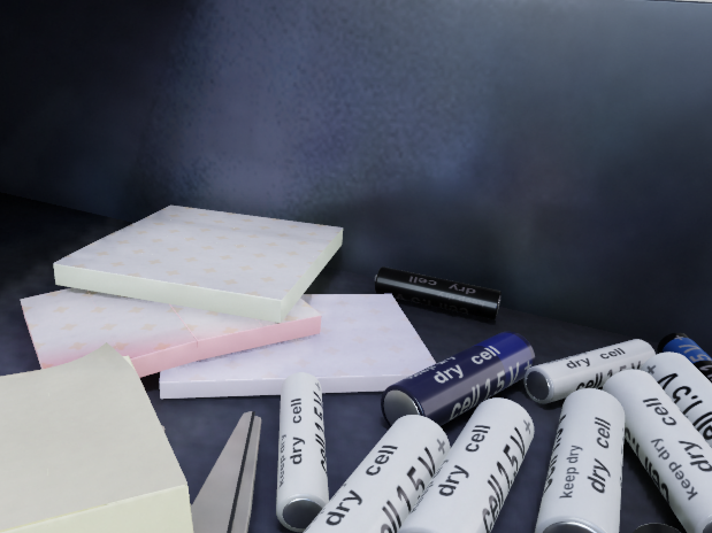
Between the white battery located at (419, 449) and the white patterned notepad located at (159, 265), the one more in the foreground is the white battery.
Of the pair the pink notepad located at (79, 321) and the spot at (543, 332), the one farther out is the spot at (543, 332).
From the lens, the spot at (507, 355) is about 16.8 centimetres away.
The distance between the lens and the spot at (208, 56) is 23.5 centimetres.
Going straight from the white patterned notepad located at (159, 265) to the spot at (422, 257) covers 9.8 centimetres.
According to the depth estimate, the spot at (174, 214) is 24.0 centimetres from the camera.
